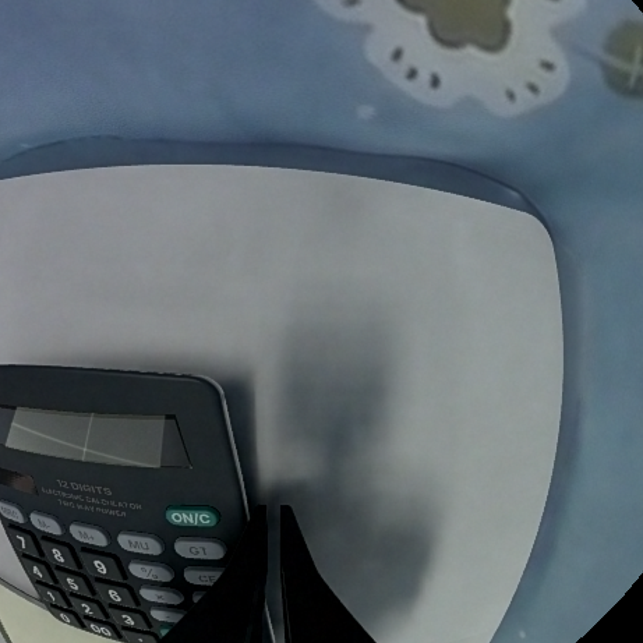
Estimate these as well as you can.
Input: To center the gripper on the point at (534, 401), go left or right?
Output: Hmm, right.
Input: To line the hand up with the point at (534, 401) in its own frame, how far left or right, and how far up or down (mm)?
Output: To center the point at (534, 401) on the tool axis, the gripper moves 122 mm to the right and 15 mm up.
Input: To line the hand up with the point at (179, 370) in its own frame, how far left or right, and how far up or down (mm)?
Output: It's 36 mm to the left and 35 mm up.
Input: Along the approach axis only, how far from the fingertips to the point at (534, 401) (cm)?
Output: The point at (534, 401): 3 cm.
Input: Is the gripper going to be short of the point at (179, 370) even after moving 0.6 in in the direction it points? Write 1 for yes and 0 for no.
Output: 1
